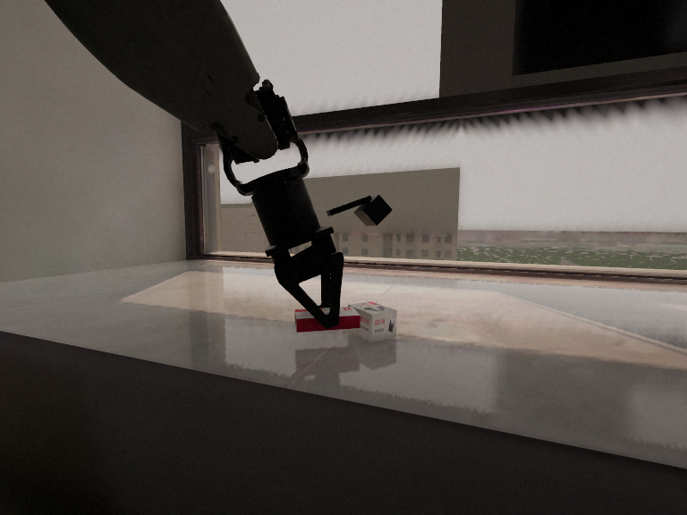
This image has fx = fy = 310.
distance from camera to the spot at pixel (294,237)?
Estimated at 308 millimetres.
If you measured from the camera, how much farther would the spot at pixel (496,94) be than the staple box at (346,320)?
446 millimetres, approximately.
Need to know how much deeper the small white box at (374,331) is than the spot at pixel (135,28).
By about 143 millimetres.
I'm checking: the spot at pixel (199,48) further than 400 millimetres from the camera? Return a boolean.
false
How far is it from the staple box at (346,320) over to the small white box at (374,331)?
It comes to 35 millimetres.
From this vantage point, how far off is the spot at pixel (682,66)?
The camera is 664 millimetres from the spot at pixel (682,66).
Is the spot at pixel (613,91) more than 290 millimetres from where the picture was taken? Return a boolean.
true
